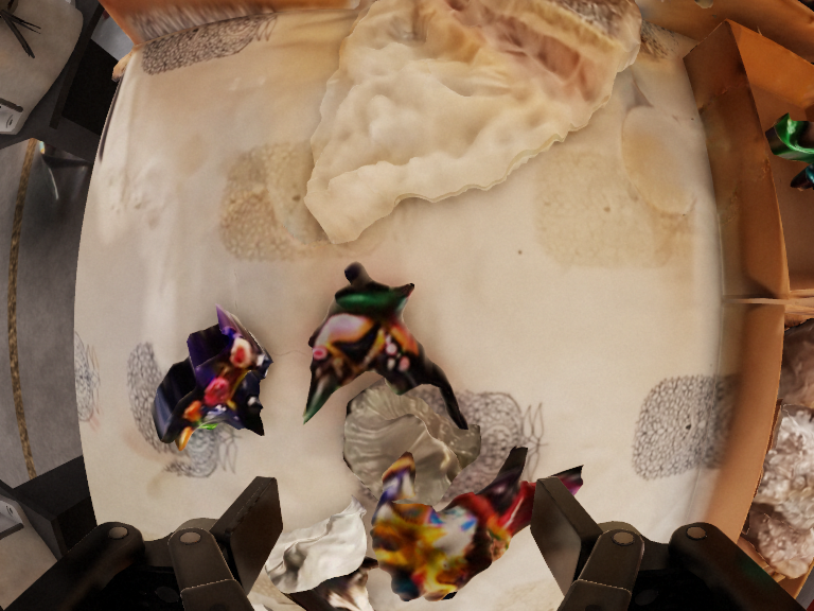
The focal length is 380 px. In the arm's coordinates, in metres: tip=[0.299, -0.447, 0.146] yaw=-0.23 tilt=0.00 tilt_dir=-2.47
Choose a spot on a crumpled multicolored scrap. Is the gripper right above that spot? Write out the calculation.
Crumpled multicolored scrap: pixel (360, 337)
Where the gripper would land: (406, 422)
Error right in the picture ≈ -0.024 m
Error up in the picture ≈ 0.048 m
Picture right, in the arm's axes = (cos(yaw), sin(yaw)) = (cos(-0.23), sin(-0.23)) = (0.974, -0.228)
Picture up, in the arm's axes = (-sin(yaw), cos(yaw)) = (0.228, 0.974)
Move = error right × picture right + error up × picture up = -0.024 × (0.974, -0.228) + 0.048 × (0.228, 0.974) = (-0.012, 0.052) m
New position = tip + move = (0.299, -0.447) + (-0.012, 0.052) = (0.287, -0.395) m
Length of the move = √((-0.012)² + 0.052²) = 0.053 m
Lined up (within 0.02 m)? 0.053 ≥ 0.02, so no
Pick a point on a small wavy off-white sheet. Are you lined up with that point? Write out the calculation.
Small wavy off-white sheet: pixel (314, 562)
Where the gripper would land: (406, 422)
Error right in the picture ≈ -0.058 m
Error up in the picture ≈ -0.097 m
Picture right, in the arm's axes = (cos(yaw), sin(yaw)) = (cos(-0.23), sin(-0.23)) = (0.974, -0.228)
Picture up, in the arm's axes = (-sin(yaw), cos(yaw)) = (0.228, 0.974)
Move = error right × picture right + error up × picture up = -0.058 × (0.974, -0.228) + (-0.097) × (0.228, 0.974) = (-0.079, -0.081) m
New position = tip + move = (0.299, -0.447) + (-0.079, -0.081) = (0.220, -0.528) m
Length of the move = √((-0.079)² + (-0.081)²) = 0.113 m
Lined up (within 0.02 m)? 0.113 ≥ 0.02, so no
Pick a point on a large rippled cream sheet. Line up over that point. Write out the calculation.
Large rippled cream sheet: pixel (421, 91)
Where the gripper would land: (406, 422)
Error right in the picture ≈ 0.010 m
Error up in the picture ≈ 0.194 m
Picture right, in the arm's axes = (cos(yaw), sin(yaw)) = (cos(-0.23), sin(-0.23)) = (0.974, -0.228)
Picture up, in the arm's axes = (-sin(yaw), cos(yaw)) = (0.228, 0.974)
Move = error right × picture right + error up × picture up = 0.010 × (0.974, -0.228) + 0.194 × (0.228, 0.974) = (0.054, 0.187) m
New position = tip + move = (0.299, -0.447) + (0.054, 0.187) = (0.353, -0.260) m
Length of the move = √(0.054² + 0.187²) = 0.195 m
Lined up to begin with (within 0.02 m)? 0.195 ≥ 0.02, so no
